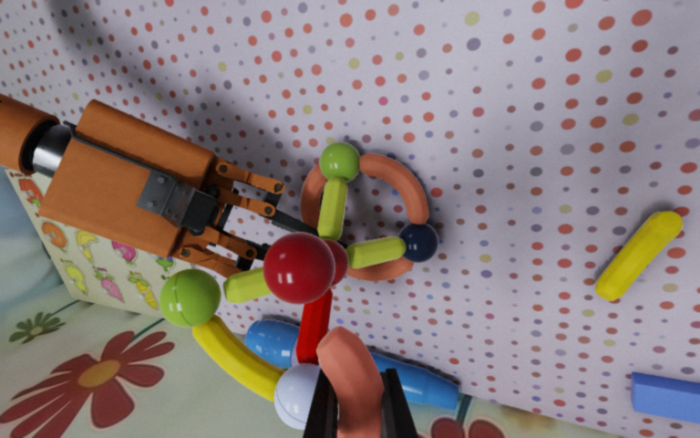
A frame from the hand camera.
end effector lateral offset to the blue block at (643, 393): 0.238 m right
pre-approach gripper alignment for the curved stick at (412, 198): 0.047 m right and 0.061 m up
fingers to the curved stick at (412, 198) forward along the approach axis: 0.156 m
end effector to the yellow curved stick at (216, 334) axial: 0.073 m
tool-frame planar end effector move to the green ball at (195, 299): 0.092 m left and 0.016 m up
